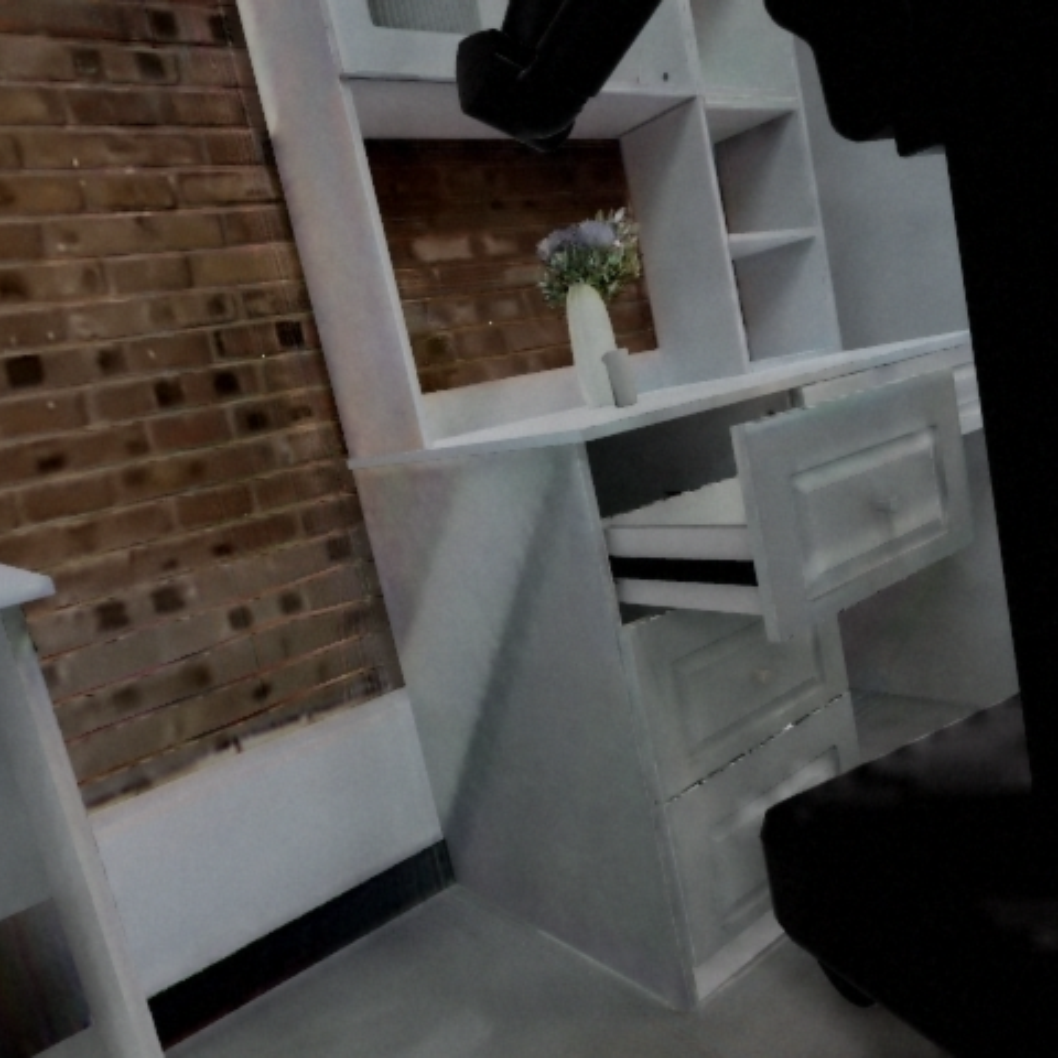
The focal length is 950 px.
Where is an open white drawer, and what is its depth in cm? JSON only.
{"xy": [785, 541], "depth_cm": 94.6}
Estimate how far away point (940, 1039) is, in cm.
93.3
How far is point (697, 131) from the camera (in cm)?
172.9
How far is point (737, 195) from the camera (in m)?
2.045
